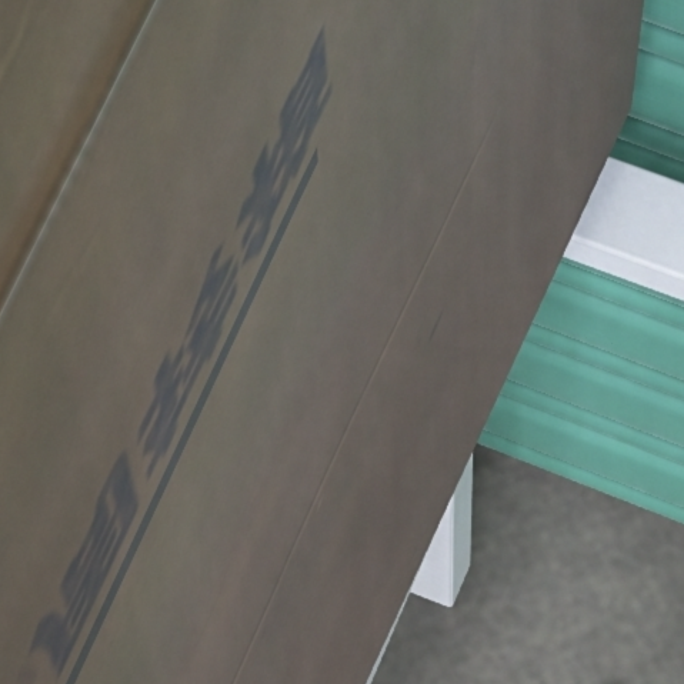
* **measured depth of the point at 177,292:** 61 centimetres
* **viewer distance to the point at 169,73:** 55 centimetres
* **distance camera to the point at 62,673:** 64 centimetres
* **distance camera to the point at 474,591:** 154 centimetres
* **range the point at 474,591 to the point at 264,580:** 73 centimetres
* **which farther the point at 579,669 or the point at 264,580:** the point at 579,669
